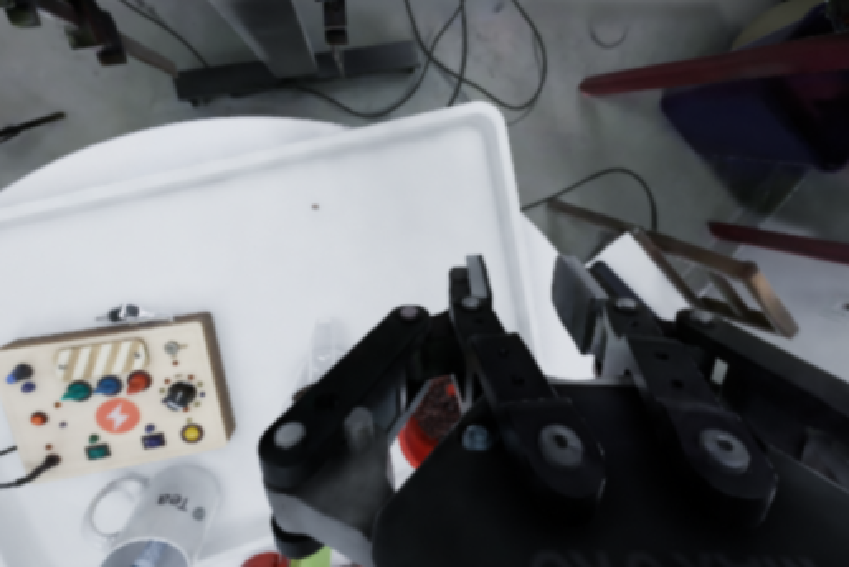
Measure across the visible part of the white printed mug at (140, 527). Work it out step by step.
Physical span ~ 11.8 cm
Edges: (87, 507), (199, 550)
Apparent span = sqrt((199 - 87)**2 + (550 - 507)**2) = 120 px
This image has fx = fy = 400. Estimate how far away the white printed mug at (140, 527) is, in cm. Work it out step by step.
Depth = focal length * physical span / apparent span = 400 * 11.8 / 120 = 39.3 cm
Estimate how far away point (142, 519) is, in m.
0.398
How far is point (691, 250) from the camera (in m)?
0.824
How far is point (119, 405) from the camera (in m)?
0.417
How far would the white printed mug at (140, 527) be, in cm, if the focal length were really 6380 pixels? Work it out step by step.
Depth = focal length * physical span / apparent span = 6380 * 11.8 / 120 = 627.4 cm
